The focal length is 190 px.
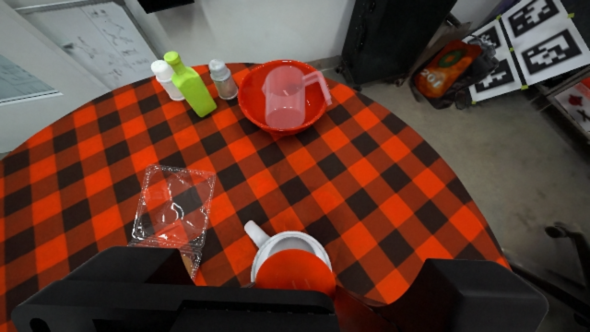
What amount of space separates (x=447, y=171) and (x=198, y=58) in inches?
52.72

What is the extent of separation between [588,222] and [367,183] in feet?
5.41

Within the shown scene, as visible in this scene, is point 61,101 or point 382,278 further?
point 61,101

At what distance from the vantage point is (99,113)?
381 millimetres

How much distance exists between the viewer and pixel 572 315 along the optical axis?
33.52 inches

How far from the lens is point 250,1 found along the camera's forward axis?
3.074 ft

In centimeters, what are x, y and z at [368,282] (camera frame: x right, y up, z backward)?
(10.6, -16.9, -26.8)

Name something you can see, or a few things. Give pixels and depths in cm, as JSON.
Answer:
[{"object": "clear egg carton", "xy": [186, 194], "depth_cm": 30.1}, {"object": "clear plastic jug", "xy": [284, 89], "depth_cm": 30.7}, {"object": "green bottle", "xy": [194, 81], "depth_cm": 31.2}, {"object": "grey shaker", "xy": [229, 89], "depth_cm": 37.5}]

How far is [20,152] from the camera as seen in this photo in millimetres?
347

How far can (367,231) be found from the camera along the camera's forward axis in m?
0.29

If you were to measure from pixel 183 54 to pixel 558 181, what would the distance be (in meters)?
2.33

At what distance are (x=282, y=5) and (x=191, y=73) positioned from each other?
991 millimetres

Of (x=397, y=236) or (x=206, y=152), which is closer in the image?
(x=397, y=236)

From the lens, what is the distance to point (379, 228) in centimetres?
29.7

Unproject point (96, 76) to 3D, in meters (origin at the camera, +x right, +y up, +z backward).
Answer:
(-1.075, 0.487, -1.002)

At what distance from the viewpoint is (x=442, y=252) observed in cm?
28.4

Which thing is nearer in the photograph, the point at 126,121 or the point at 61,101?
the point at 126,121

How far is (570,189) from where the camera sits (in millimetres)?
1080
